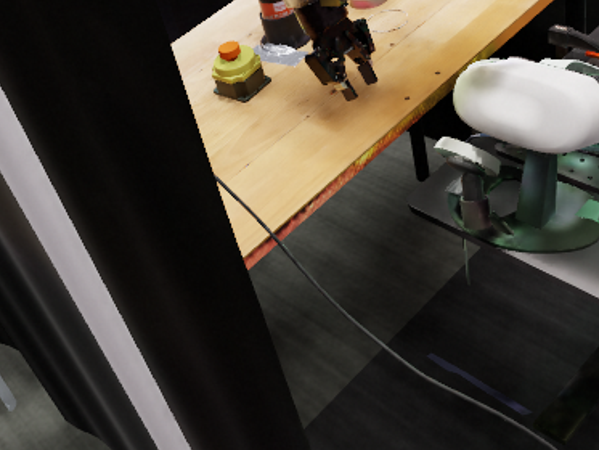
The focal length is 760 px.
(1) The white vr headset at x=533, y=105 and the emergency stop button at x=238, y=73: which is further from the camera?
Solution: emergency stop button
(2) The surface at x=167, y=378 and the surface at x=13, y=24: which is further from the camera?
Solution: surface at x=167, y=378
(3) The surface at x=328, y=256 and the surface at x=283, y=7: which is further from the camera?
Solution: surface at x=328, y=256
